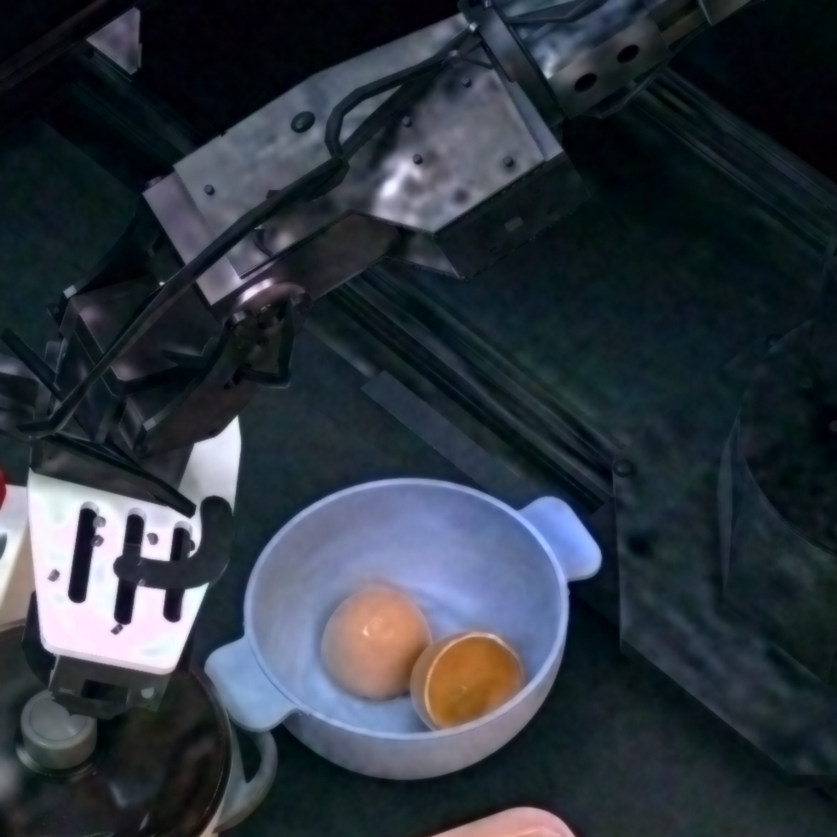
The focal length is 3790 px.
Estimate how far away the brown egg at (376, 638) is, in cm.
144.2
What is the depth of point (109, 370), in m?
1.12
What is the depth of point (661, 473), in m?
1.46
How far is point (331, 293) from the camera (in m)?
1.55
